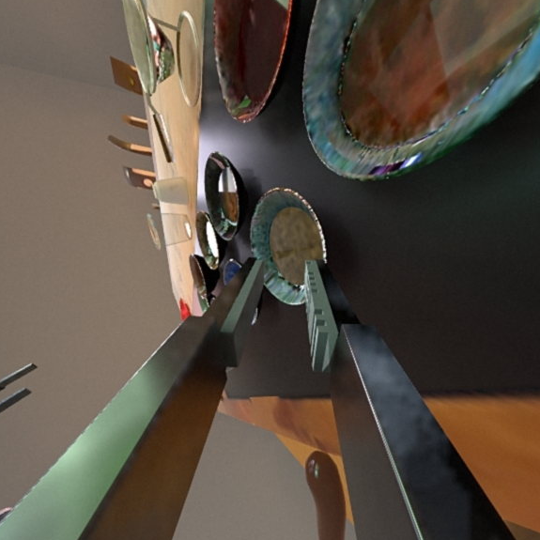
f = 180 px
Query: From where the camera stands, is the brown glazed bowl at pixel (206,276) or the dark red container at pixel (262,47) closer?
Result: dark red container
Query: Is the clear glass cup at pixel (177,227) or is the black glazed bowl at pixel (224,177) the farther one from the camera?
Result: clear glass cup
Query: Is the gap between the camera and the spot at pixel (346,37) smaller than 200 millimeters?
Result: Yes.
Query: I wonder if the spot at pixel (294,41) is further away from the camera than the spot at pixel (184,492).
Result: Yes.
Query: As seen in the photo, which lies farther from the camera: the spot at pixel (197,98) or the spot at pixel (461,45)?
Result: spot at pixel (197,98)
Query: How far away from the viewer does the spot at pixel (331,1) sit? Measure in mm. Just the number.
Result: 80
